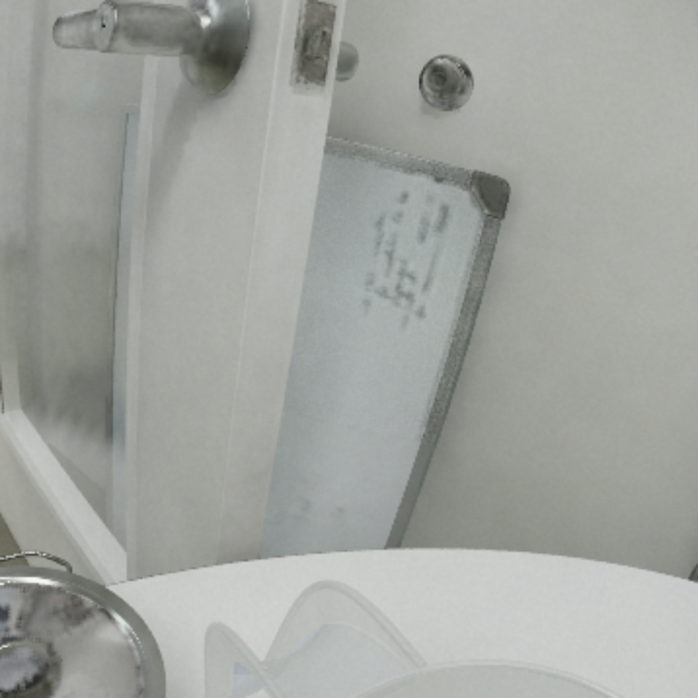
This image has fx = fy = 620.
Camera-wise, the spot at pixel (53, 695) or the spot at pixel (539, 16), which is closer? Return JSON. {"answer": "spot at pixel (53, 695)"}
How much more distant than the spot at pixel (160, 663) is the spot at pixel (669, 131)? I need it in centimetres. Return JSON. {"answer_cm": 33.3}
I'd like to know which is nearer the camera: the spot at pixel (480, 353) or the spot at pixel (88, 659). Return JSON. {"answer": "spot at pixel (88, 659)"}
